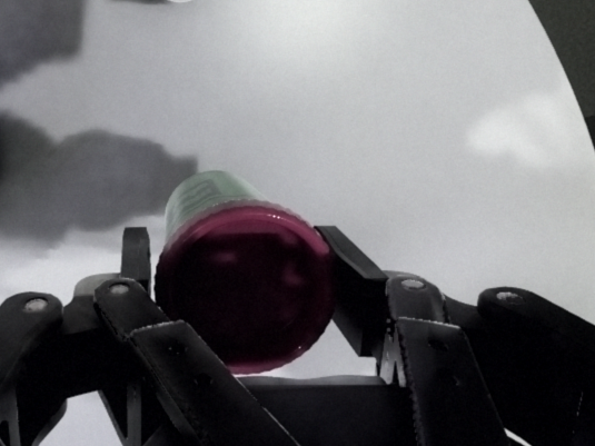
From the viewpoint of this photo, the point at column 251, row 271 is 15.2 centimetres away.
The estimated depth of the point at column 53, row 412 from the camera is 10.8 centimetres.
Given the point at column 507, row 350 and the point at column 589, row 70, the farther one from the lens is the point at column 589, row 70.
distance from the point at column 589, row 70 to the point at column 507, row 350 is roughly 122.5 centimetres
distance from the point at column 594, row 329 to the point at column 160, row 263 is roughly 9.2 centimetres
Seen from the camera, the point at column 594, row 329 lies at a depth of 12.9 centimetres.
From the viewpoint of this photo, the point at column 160, row 263 is 13.7 centimetres away.
